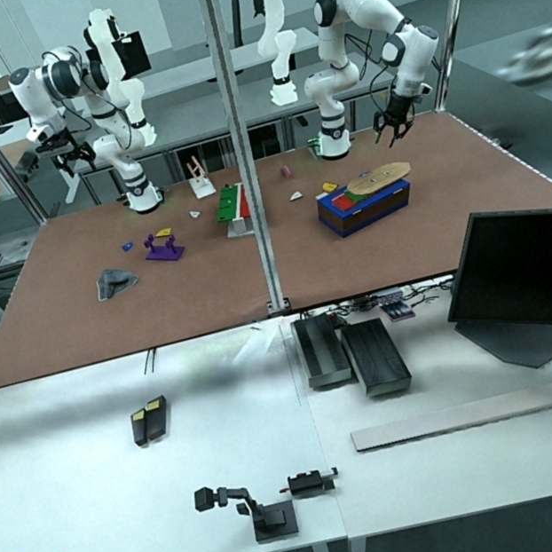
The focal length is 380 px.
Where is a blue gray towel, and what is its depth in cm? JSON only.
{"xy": [119, 282], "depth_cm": 166.5}
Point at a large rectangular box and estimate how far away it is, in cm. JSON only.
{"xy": [377, 208], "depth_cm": 153.7}
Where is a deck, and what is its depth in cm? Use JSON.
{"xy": [401, 171], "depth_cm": 156.2}
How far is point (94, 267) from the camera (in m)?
1.830
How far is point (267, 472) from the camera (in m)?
1.009
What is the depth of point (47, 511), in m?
1.075
